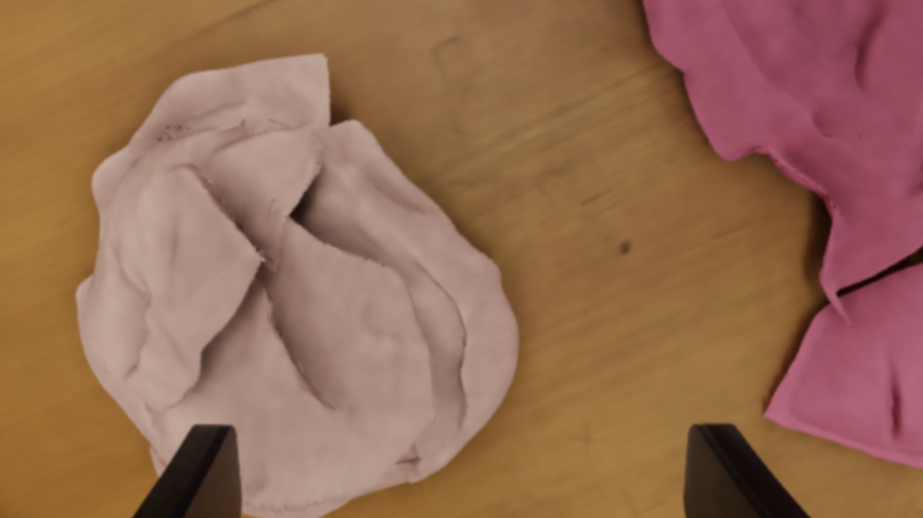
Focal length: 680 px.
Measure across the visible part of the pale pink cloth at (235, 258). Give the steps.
Physical span ~ 17.2 cm
Edge pixels: (134, 134), (418, 481)
Span in pixels = sqrt((418 - 134)**2 + (481 - 134)**2) = 448 px
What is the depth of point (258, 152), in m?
0.210
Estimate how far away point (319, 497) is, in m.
0.234
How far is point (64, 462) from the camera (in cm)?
29.1
